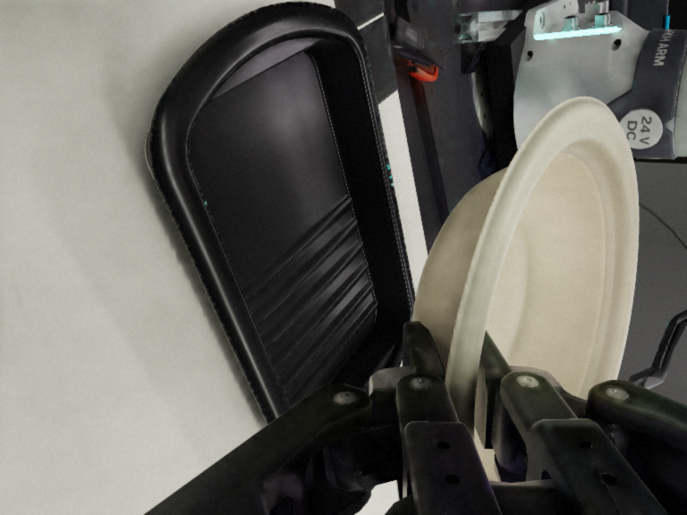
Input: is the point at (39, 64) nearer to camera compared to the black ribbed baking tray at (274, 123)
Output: Yes.
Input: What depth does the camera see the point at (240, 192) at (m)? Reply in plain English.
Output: The camera is separated from the point at (240, 192) by 0.271 metres.
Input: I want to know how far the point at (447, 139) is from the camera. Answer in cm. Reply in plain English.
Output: From the viewpoint of this photo, the point at (447, 139) is 52.2 centimetres away.
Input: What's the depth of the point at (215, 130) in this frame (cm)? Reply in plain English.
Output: The point at (215, 130) appears at a camera distance of 25.3 centimetres.
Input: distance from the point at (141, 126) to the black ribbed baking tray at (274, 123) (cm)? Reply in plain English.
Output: In the real scene, the point at (141, 126) and the black ribbed baking tray at (274, 123) are separated by 7.8 centimetres, point to point.
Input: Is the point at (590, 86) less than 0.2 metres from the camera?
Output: No.
